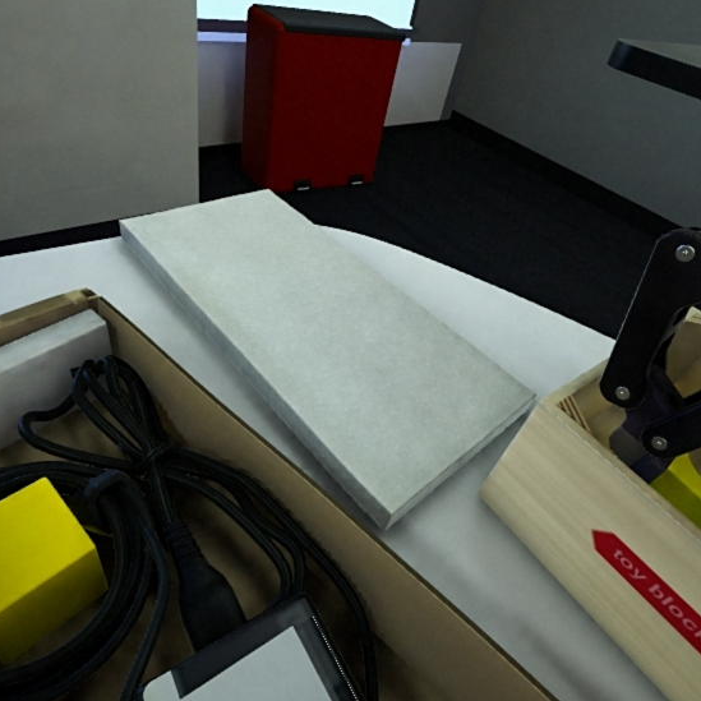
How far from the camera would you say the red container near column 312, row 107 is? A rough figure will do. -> Estimated at 177 centimeters.
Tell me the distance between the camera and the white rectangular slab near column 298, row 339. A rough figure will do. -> 25 centimeters.
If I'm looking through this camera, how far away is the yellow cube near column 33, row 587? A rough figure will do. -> It's roughly 13 centimeters from the lens.
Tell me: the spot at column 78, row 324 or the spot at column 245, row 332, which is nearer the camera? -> The spot at column 78, row 324.
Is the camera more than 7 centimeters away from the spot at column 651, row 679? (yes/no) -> yes
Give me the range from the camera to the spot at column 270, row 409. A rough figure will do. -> Estimated at 23 centimeters.
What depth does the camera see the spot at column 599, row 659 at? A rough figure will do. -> 18 centimeters from the camera.
